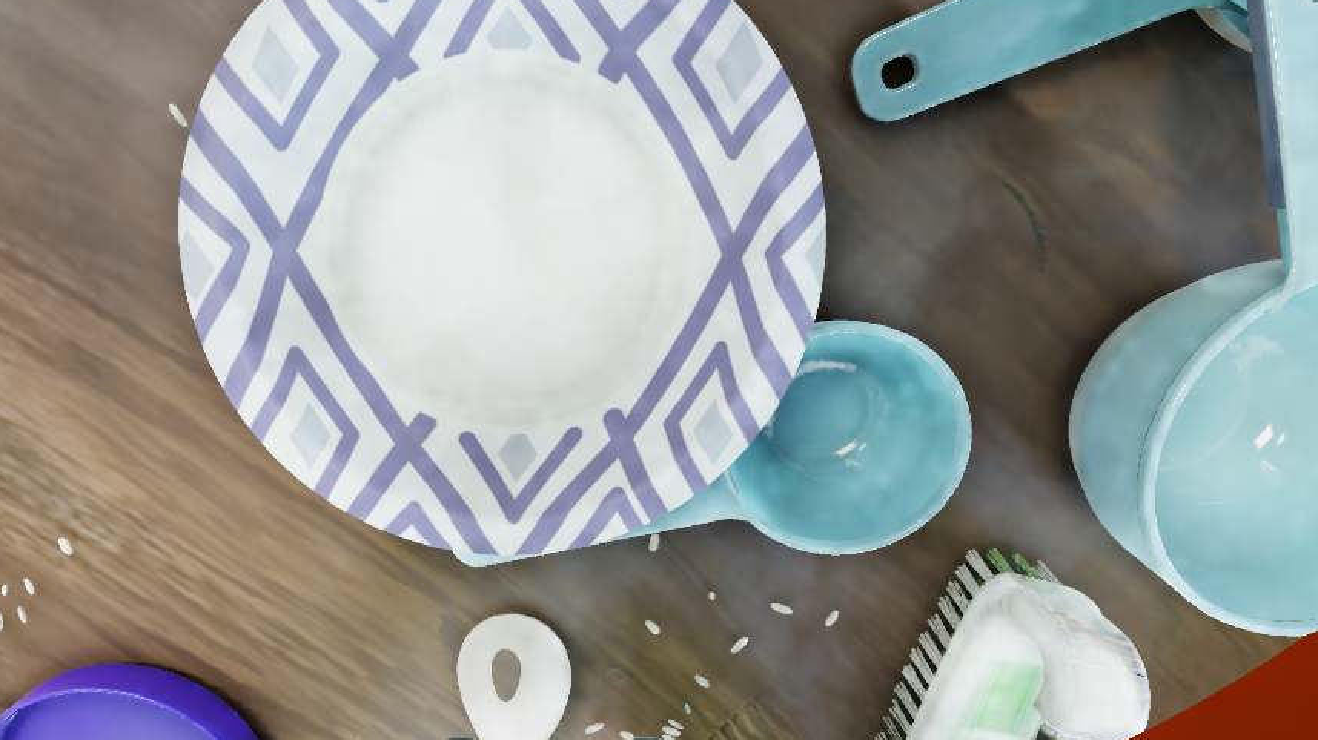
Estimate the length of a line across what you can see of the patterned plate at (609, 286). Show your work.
Real size ≈ 15.2 cm
Edges: (181, 268), (824, 268)
Apparent size = 824 - 181 = 643 px
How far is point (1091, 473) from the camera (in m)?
0.21
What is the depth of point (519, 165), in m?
0.21
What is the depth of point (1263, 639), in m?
0.26
